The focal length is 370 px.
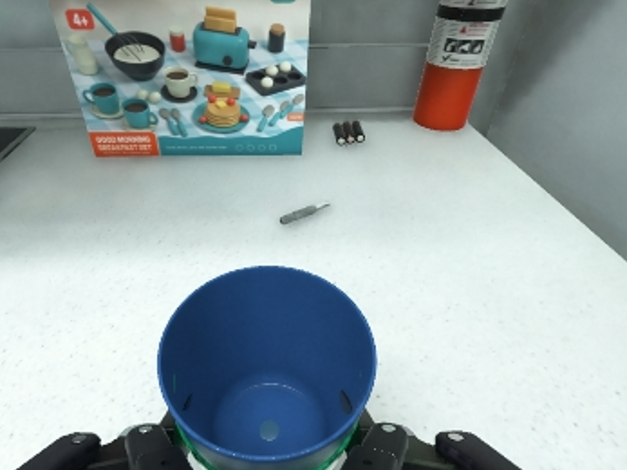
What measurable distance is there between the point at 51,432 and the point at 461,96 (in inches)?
24.15

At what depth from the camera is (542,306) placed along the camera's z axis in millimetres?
338

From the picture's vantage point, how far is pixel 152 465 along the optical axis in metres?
0.088

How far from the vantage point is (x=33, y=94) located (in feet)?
1.818

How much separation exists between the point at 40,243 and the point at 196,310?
0.299 meters

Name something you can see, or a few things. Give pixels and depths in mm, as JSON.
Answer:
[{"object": "red fire extinguisher", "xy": [465, 6], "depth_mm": 509}, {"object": "blue cup", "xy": [241, 360], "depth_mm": 184}, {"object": "toy kitchen set box", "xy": [125, 24], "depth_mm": 393}]

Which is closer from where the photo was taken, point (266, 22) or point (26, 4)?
point (266, 22)

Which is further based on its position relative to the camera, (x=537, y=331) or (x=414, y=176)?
(x=414, y=176)

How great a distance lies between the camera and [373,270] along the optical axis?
0.354m

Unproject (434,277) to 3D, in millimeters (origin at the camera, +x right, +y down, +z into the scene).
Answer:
(103, 38, 354)

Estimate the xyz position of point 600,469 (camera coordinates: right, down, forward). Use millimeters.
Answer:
(163, 136, 240)

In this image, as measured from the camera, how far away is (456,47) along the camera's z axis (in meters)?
0.539

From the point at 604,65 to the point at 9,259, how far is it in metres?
0.682

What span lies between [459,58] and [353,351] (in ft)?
1.701

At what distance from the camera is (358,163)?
0.514m

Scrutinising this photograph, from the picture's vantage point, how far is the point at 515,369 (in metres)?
0.287

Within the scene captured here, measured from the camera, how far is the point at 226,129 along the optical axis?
483 mm
